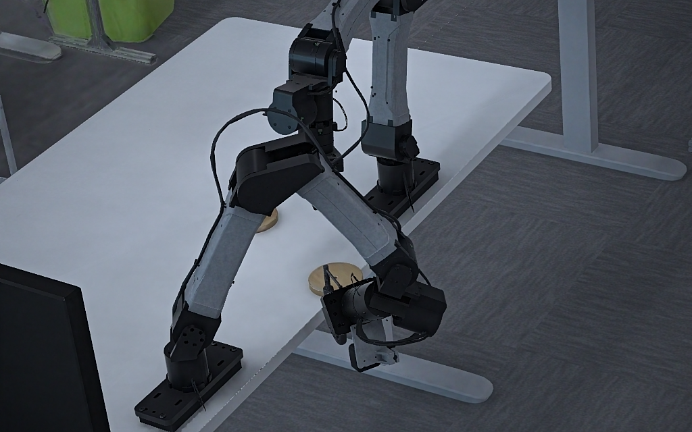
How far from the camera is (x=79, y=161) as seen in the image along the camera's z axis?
3512 millimetres

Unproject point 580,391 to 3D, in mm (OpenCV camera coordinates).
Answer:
(498, 372, 3935)

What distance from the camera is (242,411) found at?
3.989 meters

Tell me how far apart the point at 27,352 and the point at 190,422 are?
2.241 ft

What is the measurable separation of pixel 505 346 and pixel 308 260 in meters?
1.063

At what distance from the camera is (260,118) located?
358.8 centimetres

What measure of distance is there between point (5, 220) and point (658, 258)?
1667 mm

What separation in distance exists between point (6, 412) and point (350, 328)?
75.3 cm

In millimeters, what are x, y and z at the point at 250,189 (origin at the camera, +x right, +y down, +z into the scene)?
(-135, -38, 2619)

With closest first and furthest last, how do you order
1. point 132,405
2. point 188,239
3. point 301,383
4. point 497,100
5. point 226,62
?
1. point 132,405
2. point 188,239
3. point 497,100
4. point 226,62
5. point 301,383

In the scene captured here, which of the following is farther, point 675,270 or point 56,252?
point 675,270

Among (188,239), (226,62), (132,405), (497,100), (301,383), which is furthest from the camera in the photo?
(301,383)

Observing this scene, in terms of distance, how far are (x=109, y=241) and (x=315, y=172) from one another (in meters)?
0.749

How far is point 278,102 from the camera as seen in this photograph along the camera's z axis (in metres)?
2.873

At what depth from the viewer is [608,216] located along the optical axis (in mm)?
4511

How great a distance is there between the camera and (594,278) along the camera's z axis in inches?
168.88

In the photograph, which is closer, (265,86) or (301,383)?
(265,86)

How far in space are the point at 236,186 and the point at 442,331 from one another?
1607 millimetres

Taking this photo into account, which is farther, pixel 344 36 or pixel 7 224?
pixel 7 224

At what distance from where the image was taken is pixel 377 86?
314.3 centimetres

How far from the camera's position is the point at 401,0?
306.9 centimetres

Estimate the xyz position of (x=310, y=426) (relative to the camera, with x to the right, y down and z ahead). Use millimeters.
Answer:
(-75, 446, 3920)

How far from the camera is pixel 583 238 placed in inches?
174.69
